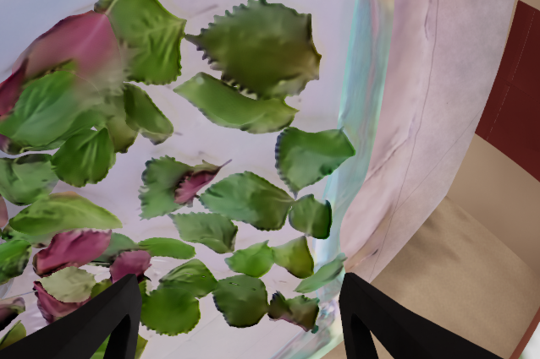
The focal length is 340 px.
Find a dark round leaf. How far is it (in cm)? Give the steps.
Position in the image: (236, 312)
Opposite edges: (215, 307), (268, 295)
Apparent span = √((268 - 215)² + (307 - 295)²) = 54 px
True span ≈ 7.2 cm
Distance = focal length × true span / apparent span = 340 × 7.2 / 54 = 45.3 cm
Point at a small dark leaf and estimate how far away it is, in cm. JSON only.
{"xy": [303, 217], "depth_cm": 32.0}
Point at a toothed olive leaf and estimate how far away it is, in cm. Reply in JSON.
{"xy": [272, 51], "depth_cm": 18.7}
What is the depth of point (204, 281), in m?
0.425
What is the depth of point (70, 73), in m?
0.173
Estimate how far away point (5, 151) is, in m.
0.221
